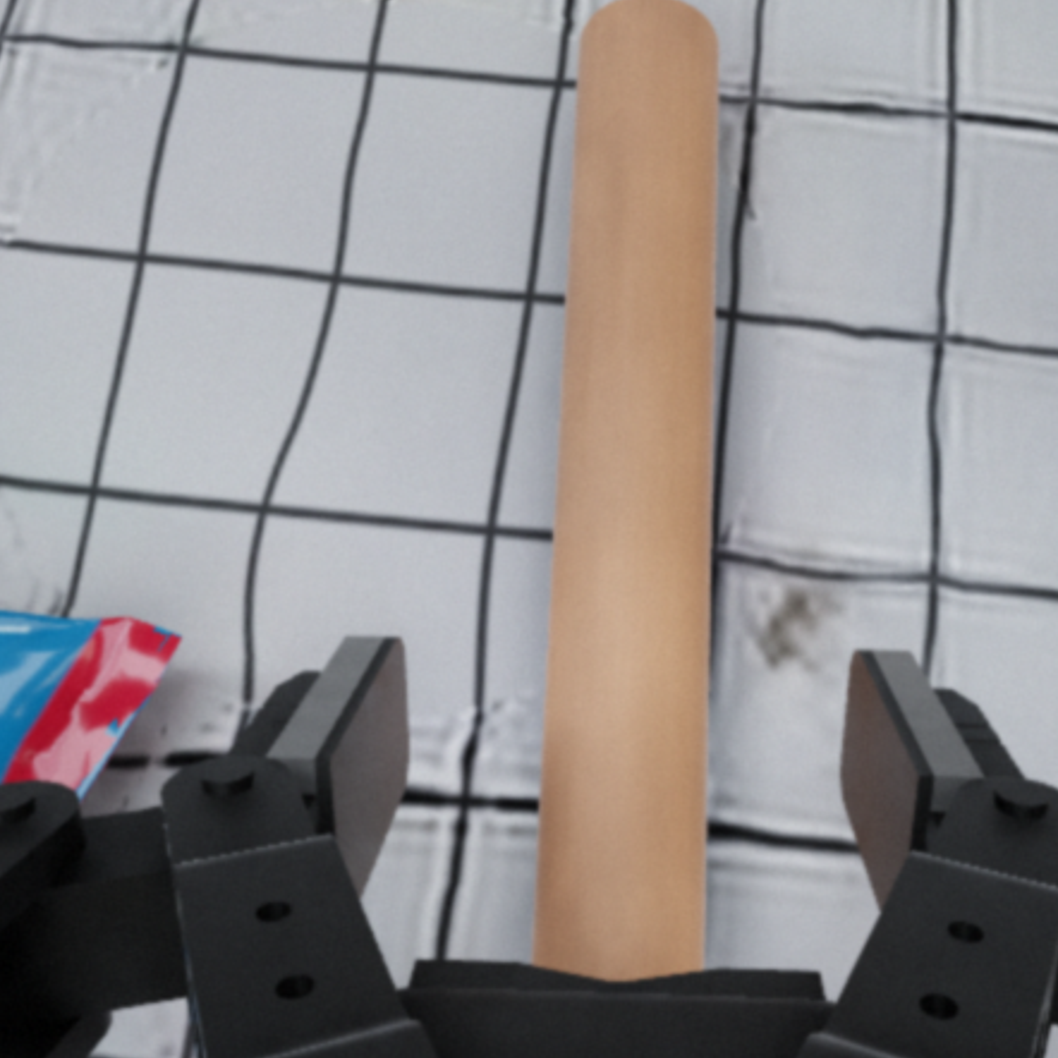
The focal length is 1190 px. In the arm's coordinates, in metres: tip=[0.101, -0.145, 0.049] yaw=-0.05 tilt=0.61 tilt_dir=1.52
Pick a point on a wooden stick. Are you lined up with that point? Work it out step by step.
Wooden stick: at (602, 704)
Going straight down, the gripper lands at: (625, 741)
Offset right in the picture ≈ -0.003 m
Offset up in the picture ≈ 0.006 m
Picture right, in the arm's axes = (cos(yaw), sin(yaw)) = (cos(-0.05), sin(-0.05)) = (0.999, -0.050)
Picture up, in the arm's axes = (-sin(yaw), cos(yaw)) = (0.050, 0.999)
Move = offset right × picture right + offset up × picture up = -0.003 × (0.999, -0.050) + 0.006 × (0.050, 0.999) = (-0.003, 0.006) m
New position = tip + move = (0.101, -0.145) + (-0.003, 0.006) = (0.098, -0.139) m
Distance to move = √((-0.003)² + 0.006²) = 0.007 m
Lined up (within 0.02 m)? 0.007 < 0.02, so yes
